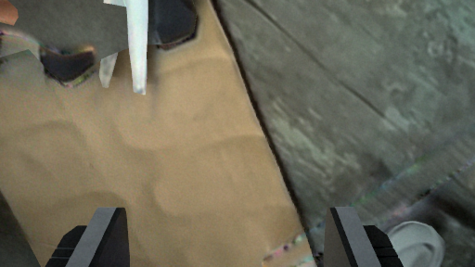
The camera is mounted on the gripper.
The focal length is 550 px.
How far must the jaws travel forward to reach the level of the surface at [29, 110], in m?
~0.121 m

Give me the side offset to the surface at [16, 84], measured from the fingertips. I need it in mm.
left 101 mm

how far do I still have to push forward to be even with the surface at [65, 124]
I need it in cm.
~12.1 cm

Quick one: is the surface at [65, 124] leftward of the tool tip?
yes

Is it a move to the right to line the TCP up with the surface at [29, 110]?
no

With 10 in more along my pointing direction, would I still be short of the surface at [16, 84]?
no

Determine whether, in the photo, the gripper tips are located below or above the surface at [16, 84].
below

